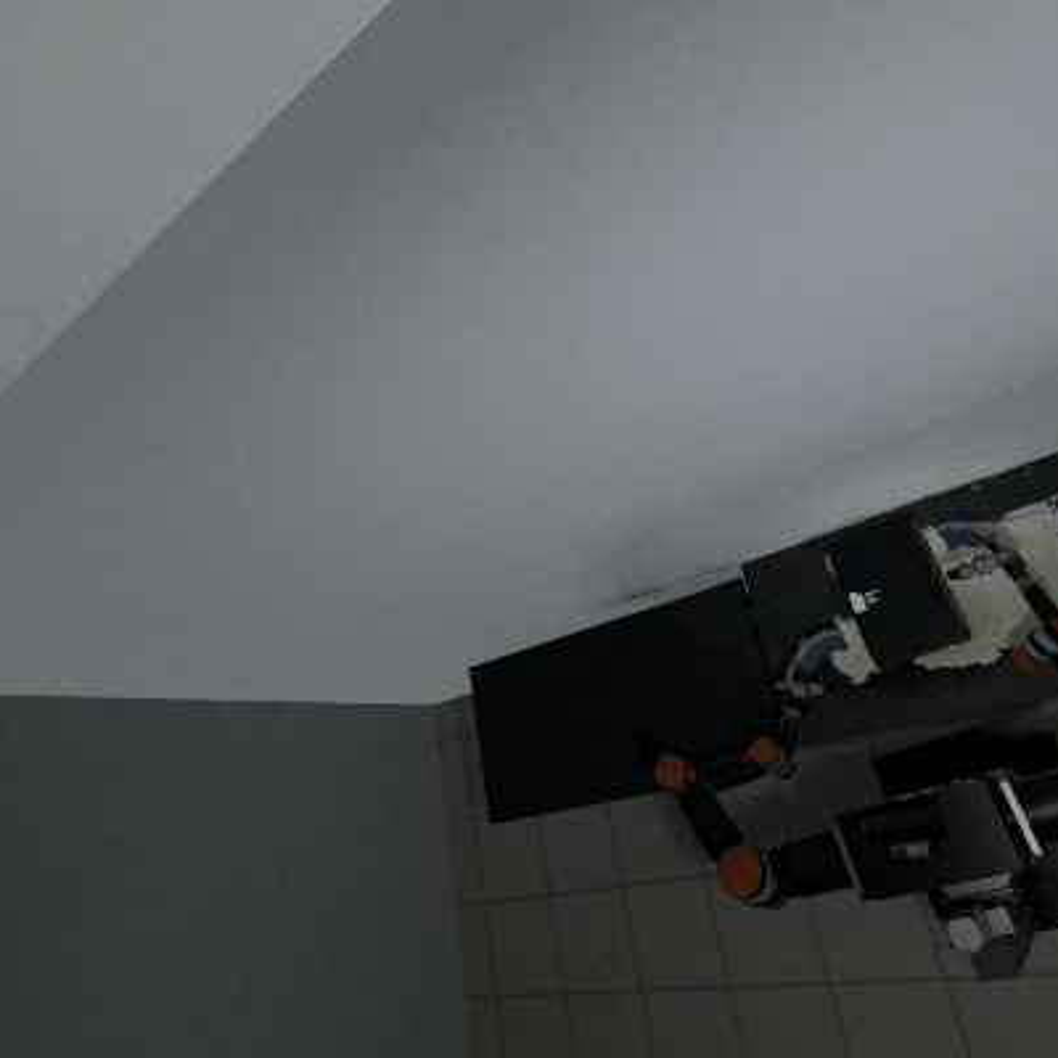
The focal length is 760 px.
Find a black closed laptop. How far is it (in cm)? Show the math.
Position in the image: (911, 577)
Edge pixels: (870, 526), (925, 655)
Apparent size = sqrt((925 - 870)^2 + (655 - 526)^2) = 140 px
Physical size: about 39.8 cm
Distance from the camera = focal length * physical size / apparent size = 760 * 39.8 / 140 = 216.1 cm
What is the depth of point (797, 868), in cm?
179.2
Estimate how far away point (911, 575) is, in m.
2.151
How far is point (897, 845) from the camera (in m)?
1.500
